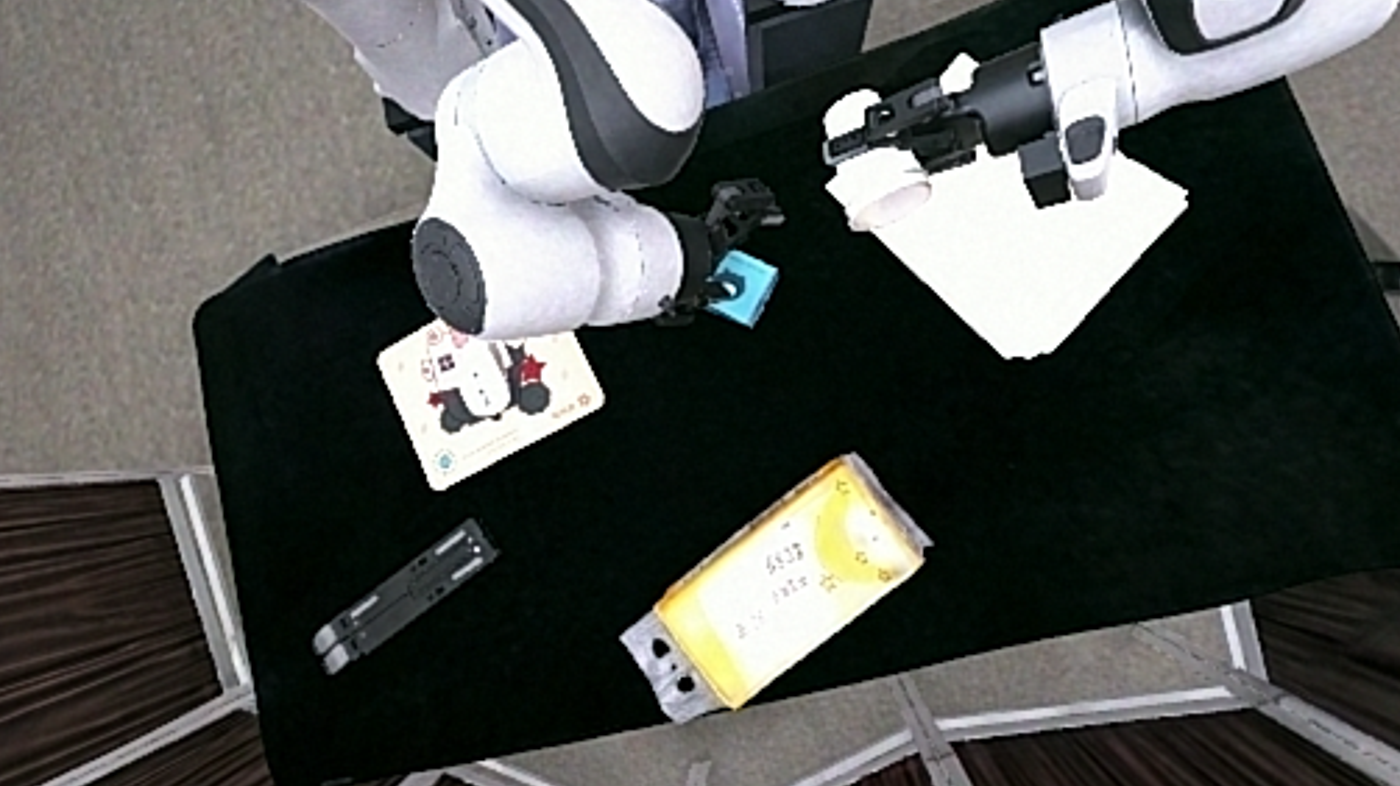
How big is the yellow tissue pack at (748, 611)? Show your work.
True span ~ 33.7 cm
Endpoints: (652, 685), (892, 501)
Span in pixels = sqrt((892 - 652)**2 + (685 - 501)**2) = 302 px
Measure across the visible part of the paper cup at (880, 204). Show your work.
True span ~ 7.5 cm
Endpoints: (850, 220), (928, 181)
Span in pixels = sqrt((928 - 850)**2 + (220 - 181)**2) = 87 px
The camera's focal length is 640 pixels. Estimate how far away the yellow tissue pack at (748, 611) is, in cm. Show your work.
Distance = focal length * true span / span in pixels = 640 * 33.7 / 302 = 71.4 cm
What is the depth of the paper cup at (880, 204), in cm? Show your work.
Distance = focal length * true span / span in pixels = 640 * 7.5 / 87 = 55.2 cm
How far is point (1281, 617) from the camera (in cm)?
94.1
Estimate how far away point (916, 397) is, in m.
0.737
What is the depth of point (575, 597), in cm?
79.2
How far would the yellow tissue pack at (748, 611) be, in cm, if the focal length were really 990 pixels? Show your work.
Distance = focal length * true span / span in pixels = 990 * 33.7 / 302 = 110.5 cm
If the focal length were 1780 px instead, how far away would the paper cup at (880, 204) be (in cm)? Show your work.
Distance = focal length * true span / span in pixels = 1780 * 7.5 / 87 = 153.4 cm
